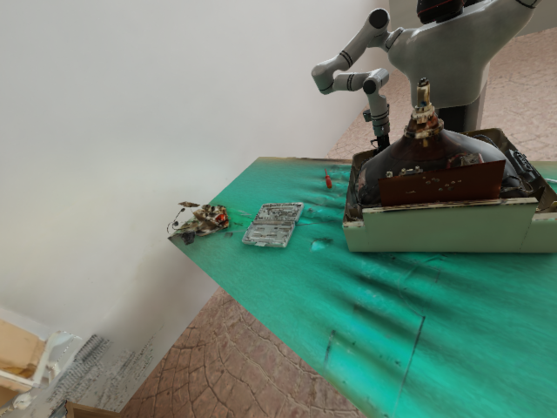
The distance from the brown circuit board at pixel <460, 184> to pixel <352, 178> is forty-one centimetres.
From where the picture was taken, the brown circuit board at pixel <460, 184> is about fifty-one centimetres away.
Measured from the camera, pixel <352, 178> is eighty-nine centimetres away.
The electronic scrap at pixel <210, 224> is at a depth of one hundred twenty-two centimetres.
